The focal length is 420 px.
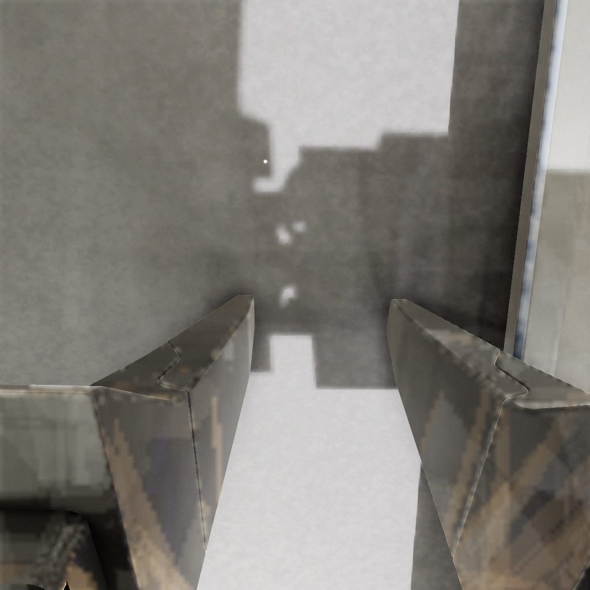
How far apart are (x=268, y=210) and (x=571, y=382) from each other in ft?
0.269

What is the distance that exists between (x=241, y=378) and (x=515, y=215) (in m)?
0.084

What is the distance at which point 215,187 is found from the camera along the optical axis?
109 mm

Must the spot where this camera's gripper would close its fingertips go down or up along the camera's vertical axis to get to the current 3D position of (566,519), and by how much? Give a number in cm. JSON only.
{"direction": "down", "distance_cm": 2.1}

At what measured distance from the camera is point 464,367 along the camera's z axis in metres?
0.071

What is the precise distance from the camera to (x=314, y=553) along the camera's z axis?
5.15 inches

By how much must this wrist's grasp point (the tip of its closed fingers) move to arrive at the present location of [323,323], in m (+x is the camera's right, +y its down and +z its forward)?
(0.001, 0.002, 0.005)

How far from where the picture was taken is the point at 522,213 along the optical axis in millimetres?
95

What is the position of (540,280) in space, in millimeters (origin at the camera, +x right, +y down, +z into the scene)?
(52, -3, 88)

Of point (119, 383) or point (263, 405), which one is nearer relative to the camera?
point (119, 383)

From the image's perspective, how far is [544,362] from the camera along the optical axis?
9.1 cm

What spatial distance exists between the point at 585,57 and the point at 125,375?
0.330ft

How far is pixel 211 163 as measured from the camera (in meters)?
0.108

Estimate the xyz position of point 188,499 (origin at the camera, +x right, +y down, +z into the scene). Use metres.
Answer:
(-0.016, 0.031, 0.064)

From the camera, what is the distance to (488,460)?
0.064 m

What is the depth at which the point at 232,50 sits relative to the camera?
0.103 m

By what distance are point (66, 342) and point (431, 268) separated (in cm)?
10.3

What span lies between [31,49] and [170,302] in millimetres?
70

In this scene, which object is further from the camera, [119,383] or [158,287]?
[158,287]

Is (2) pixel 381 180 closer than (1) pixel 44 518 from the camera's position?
No

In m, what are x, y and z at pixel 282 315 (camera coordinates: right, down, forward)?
(-0.003, 0.006, 0.116)

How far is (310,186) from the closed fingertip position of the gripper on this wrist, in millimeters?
34

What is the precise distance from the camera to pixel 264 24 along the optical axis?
0.102 m

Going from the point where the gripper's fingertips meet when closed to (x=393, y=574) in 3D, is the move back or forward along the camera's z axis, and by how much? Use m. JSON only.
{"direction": "forward", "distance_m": 0.021}
